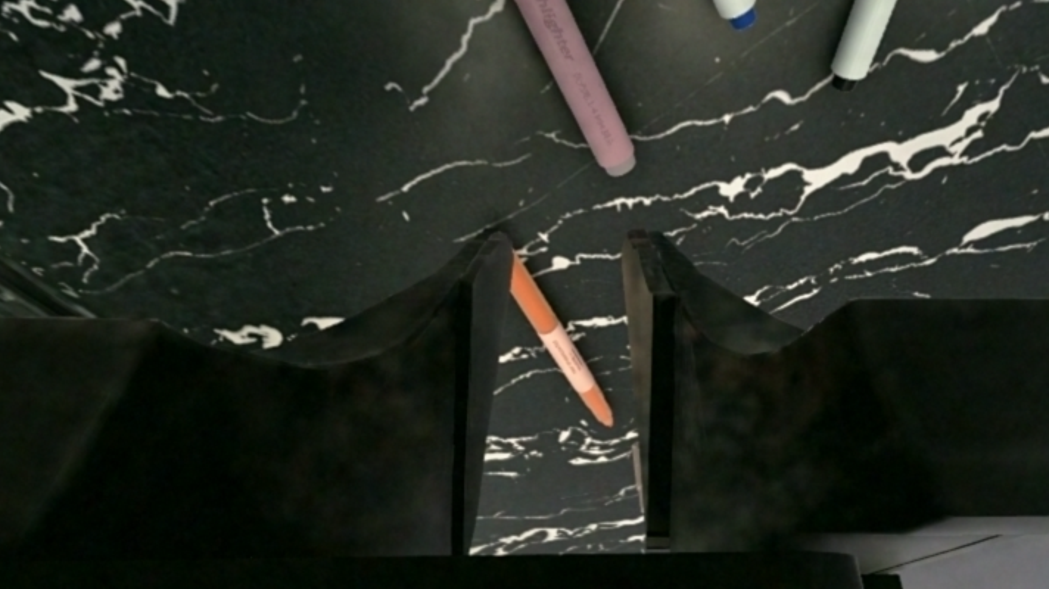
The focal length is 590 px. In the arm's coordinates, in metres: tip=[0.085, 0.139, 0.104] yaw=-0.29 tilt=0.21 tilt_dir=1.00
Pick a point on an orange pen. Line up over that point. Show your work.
Orange pen: at (560, 337)
Where the gripper would land: (561, 103)
Gap right in the image ≈ -0.005 m
Gap up in the image ≈ -0.106 m
Image right, in the arm's axes = (cos(yaw), sin(yaw)) = (cos(-0.29), sin(-0.29)) = (0.958, -0.286)
Image up, in the arm's axes = (-sin(yaw), cos(yaw)) = (0.286, 0.958)
Move = gap right × image right + gap up × image up = -0.005 × (0.958, -0.286) + (-0.106) × (0.286, 0.958) = (-0.035, -0.100) m
New position = tip + move = (0.085, 0.139) + (-0.035, -0.100) = (0.050, 0.039) m
Distance to move = √((-0.035)² + (-0.100)²) = 0.106 m
Lined up already (within 0.02 m)? 0.106 ≥ 0.02, so no
